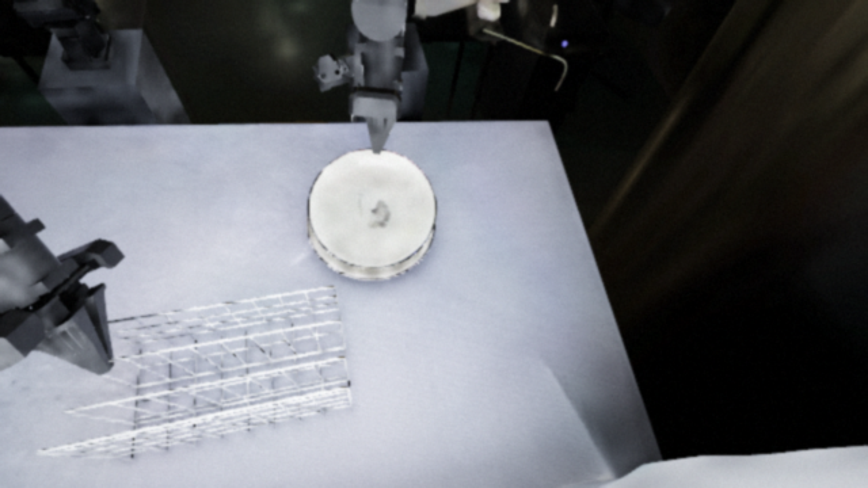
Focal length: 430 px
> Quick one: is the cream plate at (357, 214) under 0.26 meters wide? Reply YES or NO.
YES
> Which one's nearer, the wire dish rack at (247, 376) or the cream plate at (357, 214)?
wire dish rack
